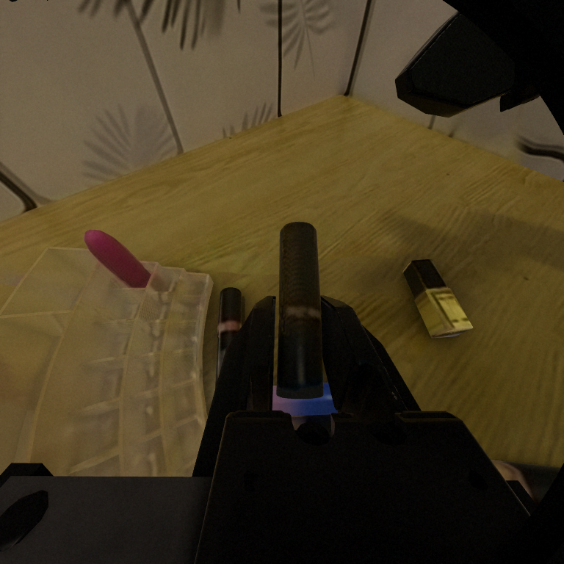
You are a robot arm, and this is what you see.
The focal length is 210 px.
Horizontal alignment with the rectangular lipstick at (x=429, y=272) requires moving which way, left or right? Tell me briefly.

For the rectangular lipstick at (x=429, y=272), it's right.

fingertips to the rectangular lipstick at (x=429, y=272), forward component along the tool axis only? (in m) Round it. Tell me briefly.

Approximately 0.07m.

